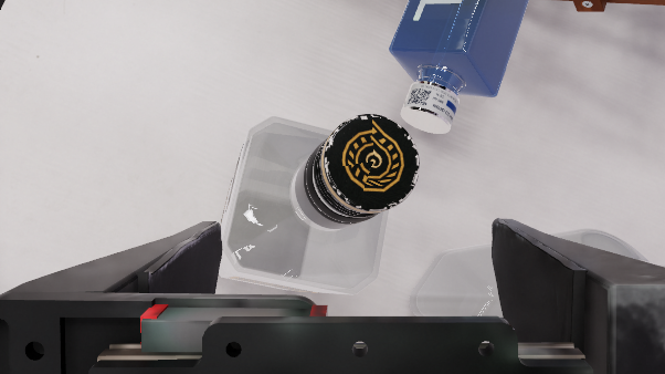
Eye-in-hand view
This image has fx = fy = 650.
- Along the gripper frame's vertical axis, how far is the point at (55, 49) from where the gripper points? (Unit: m) Round it. Answer in a sentence.
- Relative to where the jaws point in the wrist view, the point at (55, 49) is 0.09 m up.
- How far left or right should I steer the arm to line up with the point at (592, 84)? (Unit: m) Round it. Answer in a sentence.
- To be in line with the point at (592, 84), the fingertips should slide 0.20 m right.
- Looking at the image, how far left or right of the fingertips is the point at (55, 49)? (Unit: m) Round it. Answer in a sentence.
- The lateral move that lines the hand up with the point at (55, 49) is 0.20 m left.
- Which side would I find the point at (38, 194) on relative to my fingers, left or right? Answer in a sentence.
- The point at (38, 194) lies to the gripper's left.
- how far do I still have to push forward to be even with the point at (592, 84)
(Unit: m) Round it. Answer in a sentence.
- Depth-wise, along the approach, the point at (592, 84) lies in front of the fingers by 0.35 m.
- In the end effector frame, what up/down move lines me up with the point at (592, 84)? (Unit: m) Round it. Answer in a sentence.
- In the tool frame, the up-or-down offset from the tool line to the point at (592, 84) is 0.07 m up.
- What's the depth to the point at (55, 49)? (Unit: m) Round it. Answer in a sentence.
- The point at (55, 49) sits 0.44 m from the camera.
- Give me the range from the camera to the point at (38, 194). (Unit: m) Round it. Answer in a sentence.
- The z-distance from the camera to the point at (38, 194) is 0.42 m.
